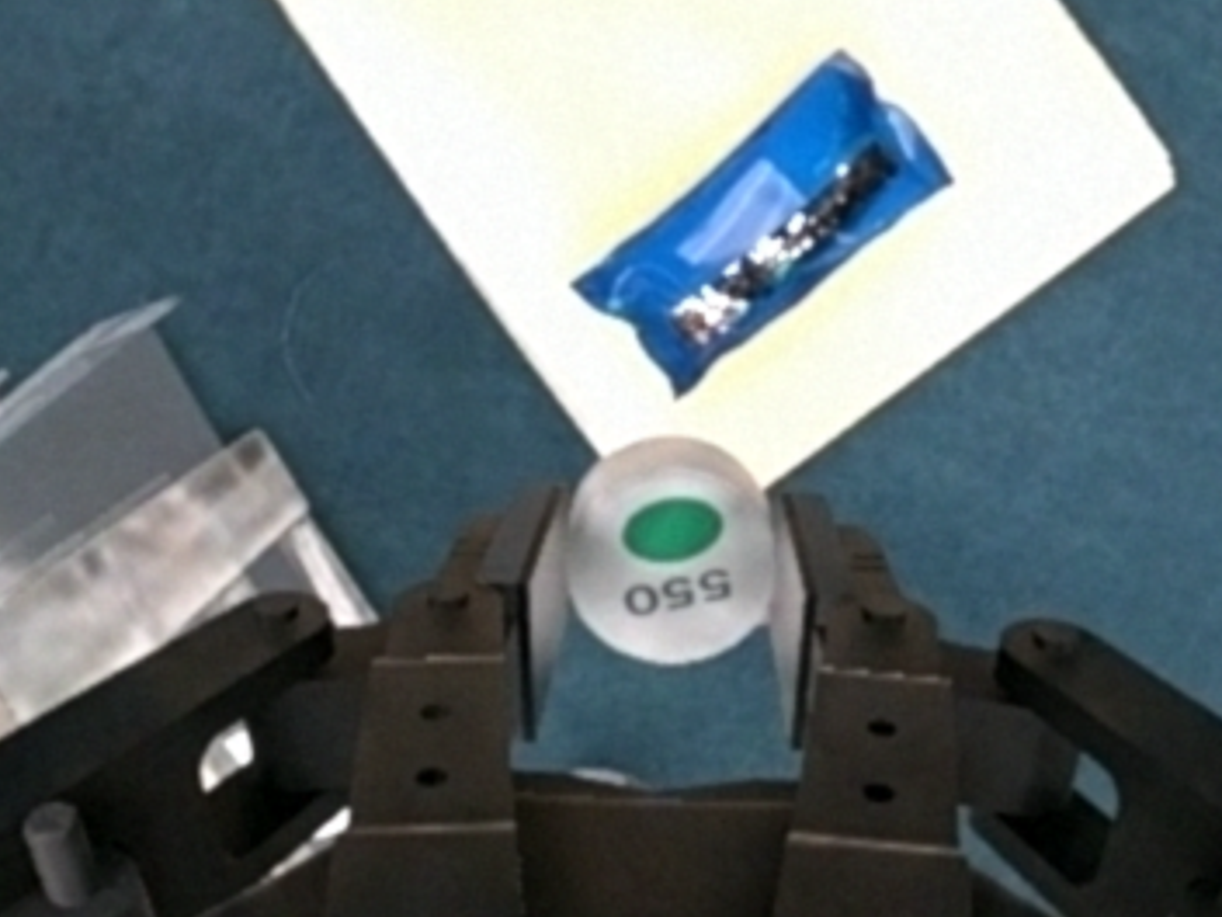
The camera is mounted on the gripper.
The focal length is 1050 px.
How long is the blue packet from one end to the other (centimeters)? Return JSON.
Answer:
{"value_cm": 12.0}
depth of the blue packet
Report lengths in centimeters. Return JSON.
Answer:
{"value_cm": 32.8}
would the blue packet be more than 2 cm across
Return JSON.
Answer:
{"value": true}
